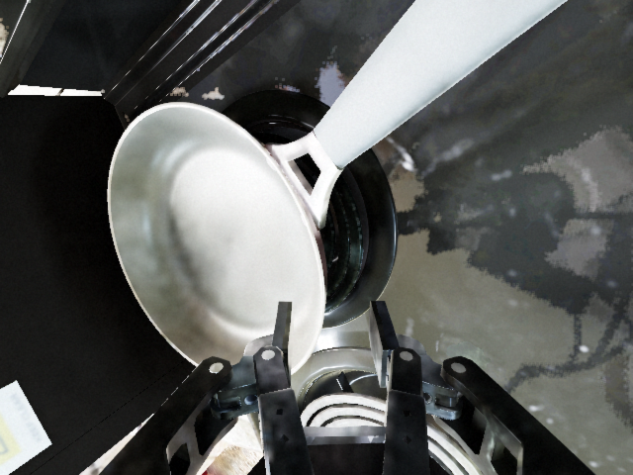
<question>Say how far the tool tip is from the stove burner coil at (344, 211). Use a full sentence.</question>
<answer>The stove burner coil at (344, 211) lies roughly 7.0 cm from the fingertips.</answer>
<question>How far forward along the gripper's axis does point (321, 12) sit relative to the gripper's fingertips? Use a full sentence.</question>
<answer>The forward offset of point (321, 12) from the gripper's fingertips along the tool axis is 8.3 cm.</answer>
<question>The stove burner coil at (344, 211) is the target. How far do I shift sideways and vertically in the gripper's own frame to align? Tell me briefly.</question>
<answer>You'd move 1.0 cm to the right and 3.9 cm up.</answer>
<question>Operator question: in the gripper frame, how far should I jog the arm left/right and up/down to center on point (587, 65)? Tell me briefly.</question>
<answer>Go 10.9 cm to the right and 11.9 cm up.</answer>
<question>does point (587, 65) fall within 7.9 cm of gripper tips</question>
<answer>nope</answer>
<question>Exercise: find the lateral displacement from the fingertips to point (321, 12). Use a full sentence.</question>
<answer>To be in line with point (321, 12), the fingertips should slide 0.5 cm to the left.</answer>
